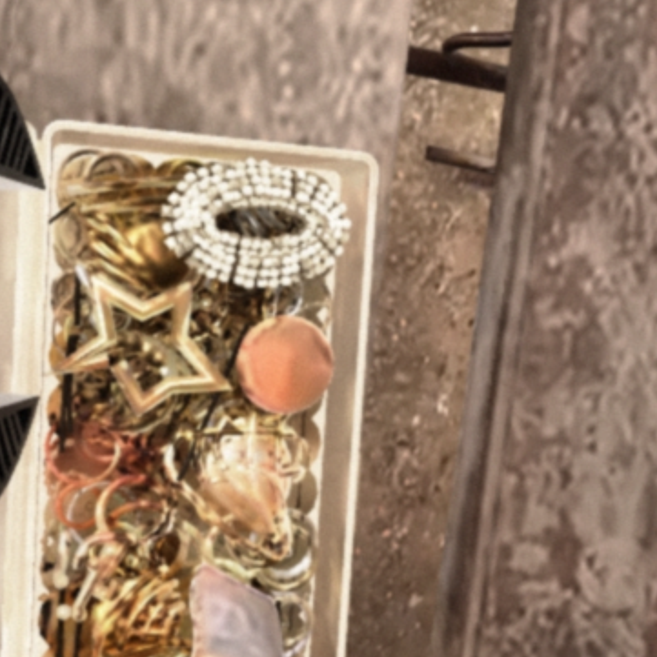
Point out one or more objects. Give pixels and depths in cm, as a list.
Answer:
- shell earring (253,464): 23.3 cm
- silver rhinestone bracelet (284,259): 22.6 cm
- pale folded sheet (232,639): 22.7 cm
- gold star charm (182,292): 22.6 cm

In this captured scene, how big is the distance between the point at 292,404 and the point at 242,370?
1.4 cm

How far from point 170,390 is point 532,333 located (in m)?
0.098

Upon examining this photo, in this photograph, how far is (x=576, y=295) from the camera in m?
0.268

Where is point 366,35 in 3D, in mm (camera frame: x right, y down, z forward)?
(9, -71, 250)

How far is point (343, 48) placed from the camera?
24.8 centimetres

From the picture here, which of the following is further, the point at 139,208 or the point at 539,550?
the point at 539,550

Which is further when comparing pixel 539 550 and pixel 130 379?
pixel 539 550

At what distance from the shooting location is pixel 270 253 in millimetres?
227

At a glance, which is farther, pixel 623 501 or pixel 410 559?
pixel 410 559

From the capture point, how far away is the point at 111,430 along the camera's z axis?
9.03 inches

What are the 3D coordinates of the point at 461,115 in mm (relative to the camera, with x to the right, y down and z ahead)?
(99, -158, 761)

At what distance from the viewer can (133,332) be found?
229 mm

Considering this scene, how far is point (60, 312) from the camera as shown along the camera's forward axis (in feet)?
0.759

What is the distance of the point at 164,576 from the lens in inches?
9.23

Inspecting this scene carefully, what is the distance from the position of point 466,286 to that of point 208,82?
545 millimetres

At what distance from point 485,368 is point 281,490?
0.229 ft

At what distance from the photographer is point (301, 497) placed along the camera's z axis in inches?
9.76
